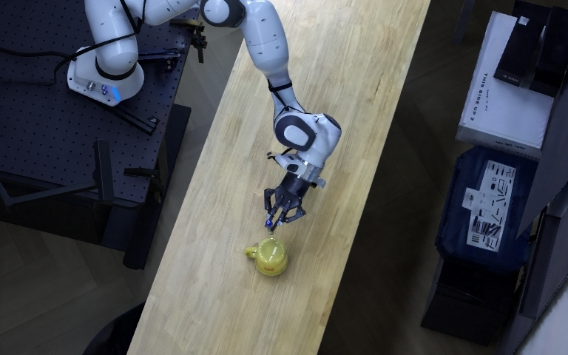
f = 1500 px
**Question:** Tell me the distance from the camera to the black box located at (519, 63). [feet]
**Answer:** approximately 15.4 ft

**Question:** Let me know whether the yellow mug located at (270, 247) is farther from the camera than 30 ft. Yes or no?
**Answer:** no

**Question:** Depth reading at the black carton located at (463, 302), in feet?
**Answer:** approximately 15.3 ft

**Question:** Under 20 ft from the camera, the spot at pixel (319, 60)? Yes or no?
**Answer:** yes

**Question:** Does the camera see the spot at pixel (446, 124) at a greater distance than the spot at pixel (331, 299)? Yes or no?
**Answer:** yes

